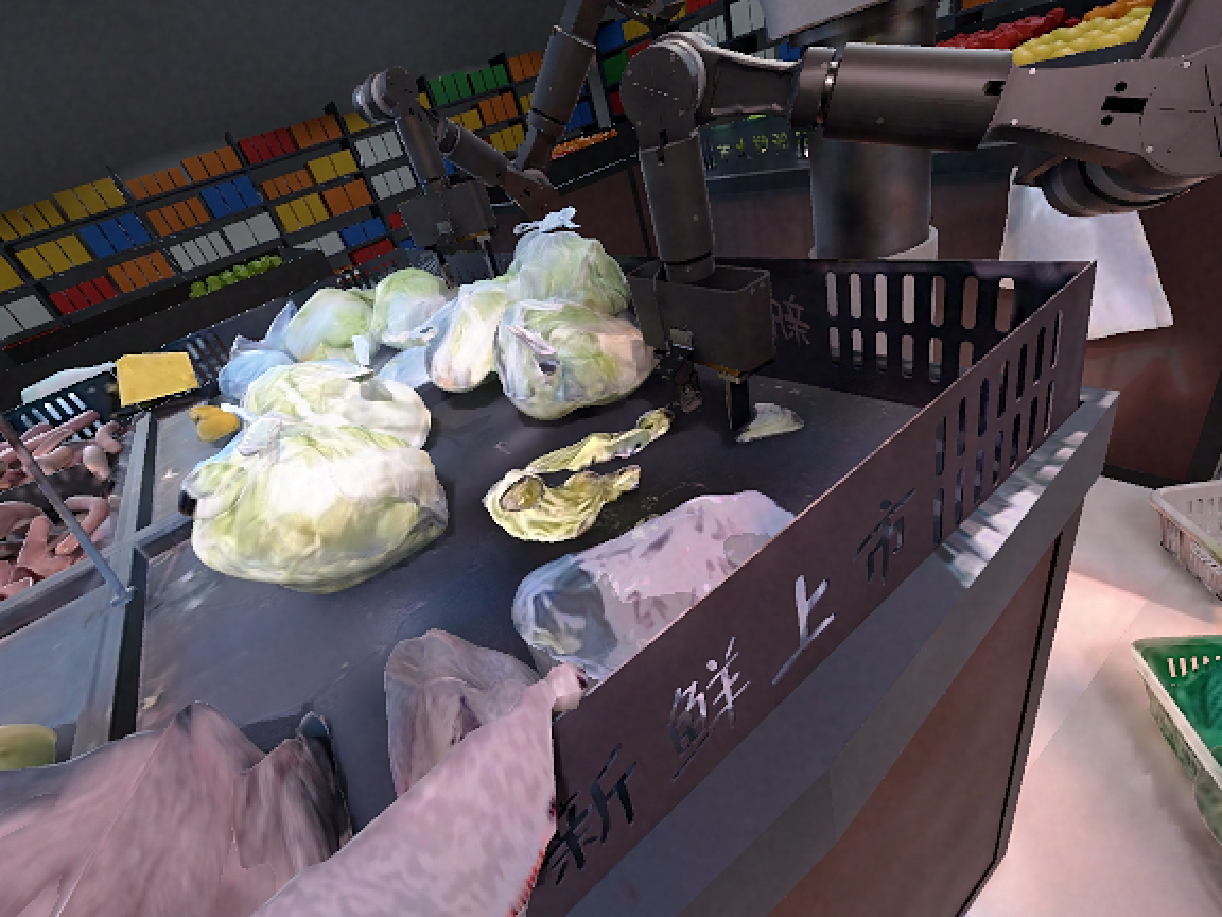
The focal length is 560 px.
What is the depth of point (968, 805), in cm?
64.7
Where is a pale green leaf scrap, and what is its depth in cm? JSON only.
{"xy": [760, 425], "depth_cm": 61.2}
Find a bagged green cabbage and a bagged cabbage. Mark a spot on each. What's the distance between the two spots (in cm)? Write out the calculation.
Bagged green cabbage: pixel (575, 274), depth ≈ 74.5 cm
Bagged cabbage: pixel (310, 476), depth ≈ 51.3 cm
Offset across the image ≈ 35.2 cm
Depth offset = 74.5 - 51.3 = 23.2 cm
Distance = √(offset across the image² + depth offset²) = √(35.2² + 23.2²) = 42.2 cm
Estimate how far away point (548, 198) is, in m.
1.11
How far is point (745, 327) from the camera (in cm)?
46.0
